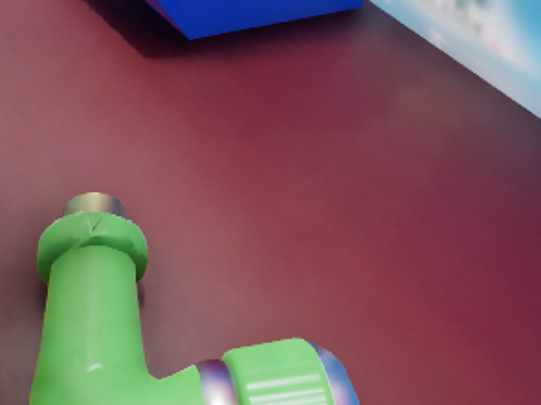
The surface at (424, 151) is at a depth of 0.268 m.
Comparing how far the surface at (507, 96) and the surface at (187, 43) are from the camera, the farther is the surface at (507, 96).
The estimated depth of the surface at (105, 374) from the camera is 0.116 m.
The Euclidean distance from the surface at (283, 94) to the surface at (507, 96) measures 0.163 m.
Depth-wise, of the surface at (347, 253) and the surface at (219, 339), the nearer is the surface at (219, 339).
The camera sees the surface at (283, 94) at a depth of 0.266 m.
